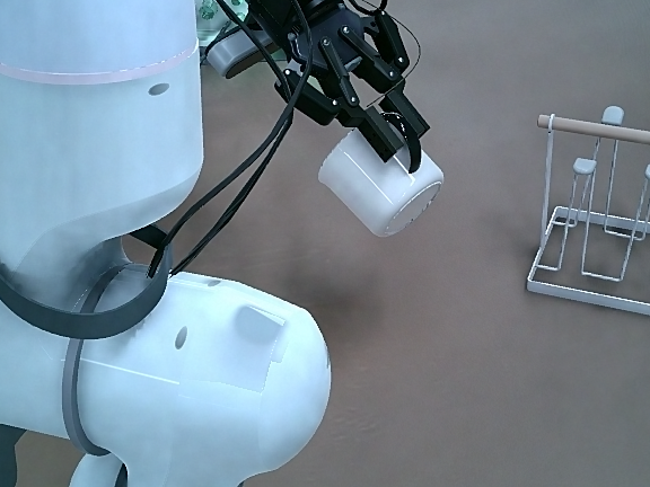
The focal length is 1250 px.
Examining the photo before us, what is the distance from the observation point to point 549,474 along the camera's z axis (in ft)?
3.630

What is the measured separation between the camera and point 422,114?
61.29 inches

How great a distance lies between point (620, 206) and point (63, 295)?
849mm

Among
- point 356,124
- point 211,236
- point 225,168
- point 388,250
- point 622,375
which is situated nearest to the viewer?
point 211,236

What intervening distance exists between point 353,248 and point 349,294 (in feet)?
0.247

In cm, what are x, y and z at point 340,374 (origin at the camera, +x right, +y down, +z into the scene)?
(1.5, 12.8, 121.6)

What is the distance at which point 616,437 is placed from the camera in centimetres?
113.4

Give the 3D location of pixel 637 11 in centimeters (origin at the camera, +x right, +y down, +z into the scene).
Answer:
(42.9, -31.9, 171.8)

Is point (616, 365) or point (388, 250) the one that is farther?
point (388, 250)

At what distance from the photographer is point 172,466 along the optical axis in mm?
698

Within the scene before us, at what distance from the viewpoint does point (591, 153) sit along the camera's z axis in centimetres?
147.1

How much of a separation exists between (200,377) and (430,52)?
1.073 m

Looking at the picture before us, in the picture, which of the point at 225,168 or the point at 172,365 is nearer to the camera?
the point at 172,365

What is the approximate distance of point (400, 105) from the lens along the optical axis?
1.117 meters

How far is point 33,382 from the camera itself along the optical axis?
0.698 m

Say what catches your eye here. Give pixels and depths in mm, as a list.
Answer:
- white wire dish rack (602, 130): 1209 mm

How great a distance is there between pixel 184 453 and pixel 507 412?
1.770 feet

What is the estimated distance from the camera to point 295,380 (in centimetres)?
67.6
